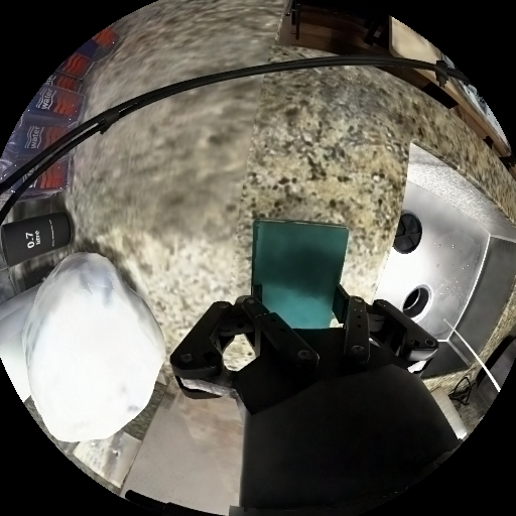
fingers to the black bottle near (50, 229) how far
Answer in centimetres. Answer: 41.5 cm
